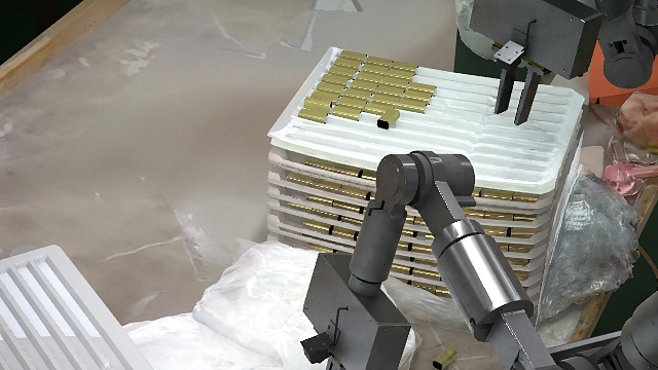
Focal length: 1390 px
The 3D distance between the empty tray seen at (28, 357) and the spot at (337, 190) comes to 0.6 meters.
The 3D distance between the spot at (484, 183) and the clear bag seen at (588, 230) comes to 0.2 meters.
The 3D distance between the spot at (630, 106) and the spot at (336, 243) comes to 0.7 meters.
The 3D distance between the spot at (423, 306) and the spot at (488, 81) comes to 0.4 meters.
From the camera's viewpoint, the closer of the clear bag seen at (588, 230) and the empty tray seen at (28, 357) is the empty tray.
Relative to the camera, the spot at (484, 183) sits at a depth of 1.9 meters.
